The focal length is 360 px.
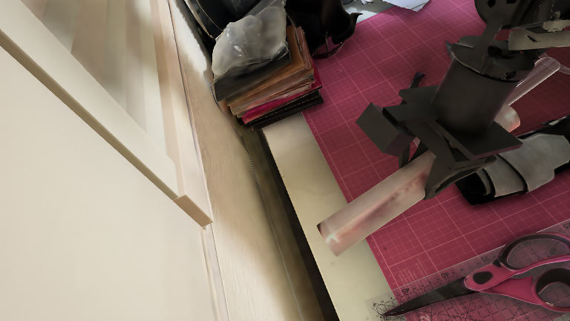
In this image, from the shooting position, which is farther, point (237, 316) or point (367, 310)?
point (367, 310)

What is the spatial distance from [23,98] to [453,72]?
1.002ft

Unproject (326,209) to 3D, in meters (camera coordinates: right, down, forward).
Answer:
(0.061, 0.072, 0.521)

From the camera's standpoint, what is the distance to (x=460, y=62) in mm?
302

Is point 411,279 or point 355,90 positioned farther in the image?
point 355,90

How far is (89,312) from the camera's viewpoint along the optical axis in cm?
12.6

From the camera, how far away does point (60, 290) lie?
0.118m

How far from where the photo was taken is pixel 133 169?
0.207m

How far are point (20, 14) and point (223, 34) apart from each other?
0.432m

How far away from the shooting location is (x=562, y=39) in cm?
24.2

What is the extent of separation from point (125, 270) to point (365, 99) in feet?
1.738

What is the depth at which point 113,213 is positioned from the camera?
167mm

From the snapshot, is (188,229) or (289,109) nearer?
(188,229)

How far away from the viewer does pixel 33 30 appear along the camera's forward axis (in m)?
0.159

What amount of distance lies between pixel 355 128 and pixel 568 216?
299 mm

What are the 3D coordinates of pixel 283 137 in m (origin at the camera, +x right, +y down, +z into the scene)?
(-0.002, -0.040, 0.628)

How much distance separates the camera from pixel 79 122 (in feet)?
0.566
